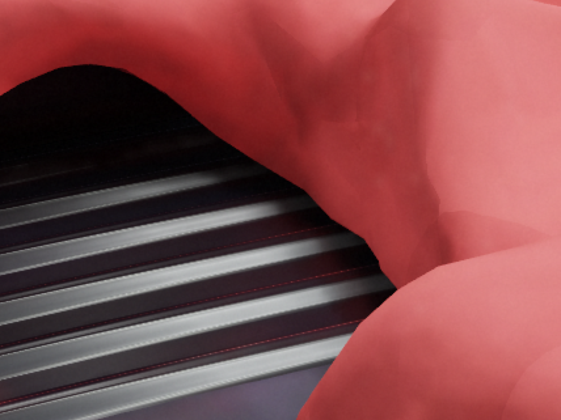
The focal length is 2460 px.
Question: Give the depth of the surface at <190, 77> relative to the camera. Answer in cm.
Answer: 43.2

Question: How far apart, point to point, are the surface at <317, 98> and the surface at <372, 391> (cm)?
Answer: 13.7

Question: Quick one: depth of the surface at <97, 346> (cm)?
Answer: 39.2

Question: What depth does the camera see the surface at <372, 391> at (cm)?
Answer: 30.0

Question: Estimate how far the surface at <190, 77> lies from the surface at <278, 410> in the physical scene. Answer in cm.
Answer: 8.1

Question: From this vantage point, how far off is the surface at <51, 292> (cm)?
Answer: 40.8

